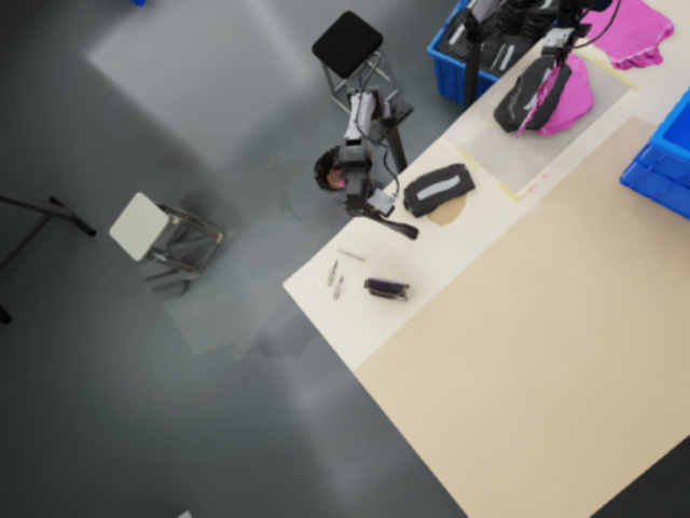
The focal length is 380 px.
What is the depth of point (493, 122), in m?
1.410
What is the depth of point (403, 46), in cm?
240.5
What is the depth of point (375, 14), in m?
2.504
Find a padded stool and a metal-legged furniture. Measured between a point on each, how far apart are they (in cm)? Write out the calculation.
Padded stool: at (348, 39), depth: about 198.9 cm
Metal-legged furniture: at (151, 223), depth: about 209.2 cm
Offset in the image plane: about 144.6 cm
Depth offset = 209.2 - 198.9 = 10.3 cm
Straight-line distance = sqrt(offset in the image plane^2 + depth offset^2) = sqrt(144.6^2 + 10.3^2) = 145.0 cm
